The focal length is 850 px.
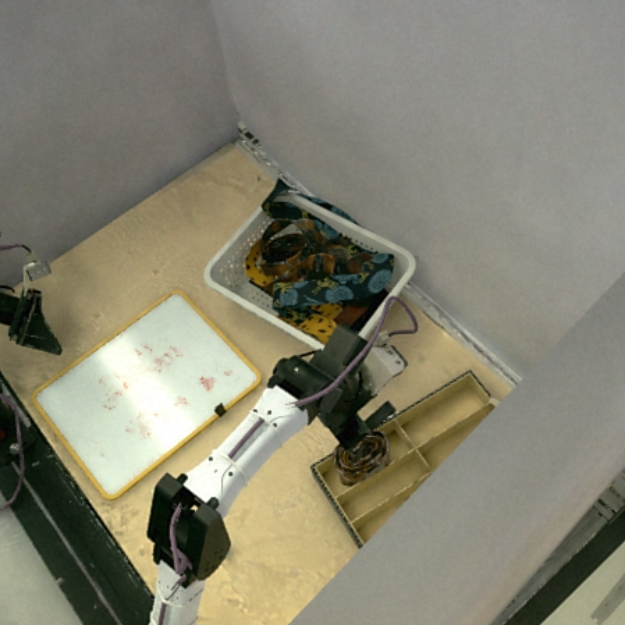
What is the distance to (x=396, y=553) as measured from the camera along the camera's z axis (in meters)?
0.57

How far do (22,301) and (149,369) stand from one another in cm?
26.5

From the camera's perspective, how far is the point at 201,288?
5.724 feet

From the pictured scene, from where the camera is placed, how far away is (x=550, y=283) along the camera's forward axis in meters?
1.30

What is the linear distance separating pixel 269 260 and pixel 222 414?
33.4cm

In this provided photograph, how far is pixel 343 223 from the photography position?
5.453ft

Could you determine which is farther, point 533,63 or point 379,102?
point 379,102

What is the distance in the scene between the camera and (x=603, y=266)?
115.9 centimetres

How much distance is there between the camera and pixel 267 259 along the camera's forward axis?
1725 mm

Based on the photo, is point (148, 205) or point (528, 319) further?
point (148, 205)

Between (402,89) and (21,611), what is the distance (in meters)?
1.05

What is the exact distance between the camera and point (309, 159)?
5.776 feet

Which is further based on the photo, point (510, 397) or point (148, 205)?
point (148, 205)

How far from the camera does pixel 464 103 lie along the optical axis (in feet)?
3.89

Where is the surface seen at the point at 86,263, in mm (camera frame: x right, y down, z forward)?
(-478, -103, 1812)

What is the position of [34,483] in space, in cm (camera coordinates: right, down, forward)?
(-50.4, 31.0, 155.6)

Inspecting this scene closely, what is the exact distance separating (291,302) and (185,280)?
0.29 meters
